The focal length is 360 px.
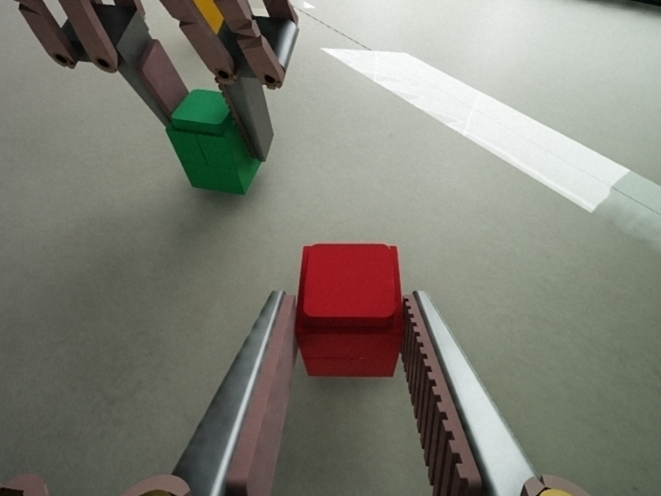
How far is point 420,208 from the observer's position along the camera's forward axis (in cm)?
20.1

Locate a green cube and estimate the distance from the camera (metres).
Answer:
[232,166], 0.183 metres

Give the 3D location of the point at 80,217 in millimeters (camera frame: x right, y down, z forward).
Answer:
(-139, -17, 204)

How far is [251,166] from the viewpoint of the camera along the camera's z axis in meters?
0.20

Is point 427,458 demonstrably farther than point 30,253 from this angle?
No

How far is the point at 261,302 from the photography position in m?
0.17

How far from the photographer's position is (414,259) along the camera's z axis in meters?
0.18

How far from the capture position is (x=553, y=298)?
6.53 inches

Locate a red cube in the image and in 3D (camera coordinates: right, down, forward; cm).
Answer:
(340, 292), at (0.3, 1.3, 10.4)

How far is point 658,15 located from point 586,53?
0.450 ft

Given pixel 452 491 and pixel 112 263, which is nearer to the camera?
pixel 452 491

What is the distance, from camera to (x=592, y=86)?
0.899 ft

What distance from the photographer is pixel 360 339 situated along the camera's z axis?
0.340 feet

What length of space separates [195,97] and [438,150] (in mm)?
149

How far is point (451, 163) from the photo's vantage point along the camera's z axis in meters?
0.22

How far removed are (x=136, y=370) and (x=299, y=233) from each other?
0.10 metres

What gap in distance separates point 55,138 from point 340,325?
0.26 meters

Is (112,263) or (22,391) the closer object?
(22,391)

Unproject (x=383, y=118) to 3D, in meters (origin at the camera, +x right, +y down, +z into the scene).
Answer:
(0.039, -0.093, 0.253)
